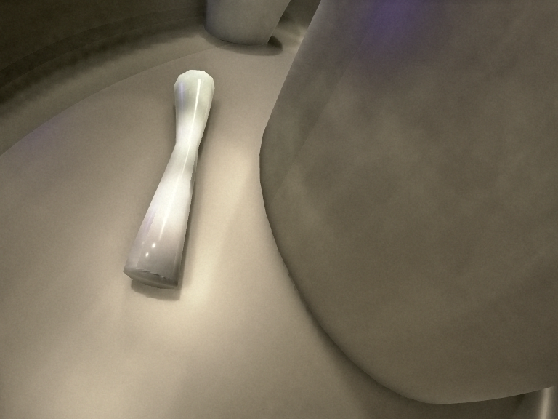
The range from the camera to the small white utensil at (157, 262) is 5cm.
Ranking the point at (322, 333) and the point at (434, 123) by depth, the farther comes out as the point at (322, 333).
The vector from the point at (434, 123) to the small white utensil at (157, 262) has a length of 6cm.
The point at (453, 369) is at a depth of 4cm.
From the lens, the point at (233, 209) is about 8cm away.
The depth at the point at (306, 102) is 6cm.
